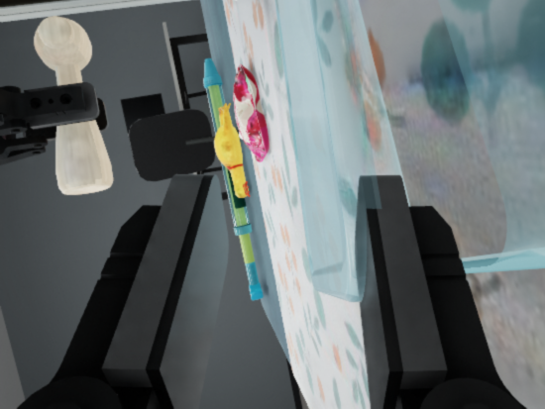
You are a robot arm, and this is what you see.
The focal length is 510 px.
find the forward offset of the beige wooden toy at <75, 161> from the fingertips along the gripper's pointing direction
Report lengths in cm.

17 cm

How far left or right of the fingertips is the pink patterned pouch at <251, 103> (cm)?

6 cm to the left

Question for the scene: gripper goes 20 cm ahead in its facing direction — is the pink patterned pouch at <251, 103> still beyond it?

Yes

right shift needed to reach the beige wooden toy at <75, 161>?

No

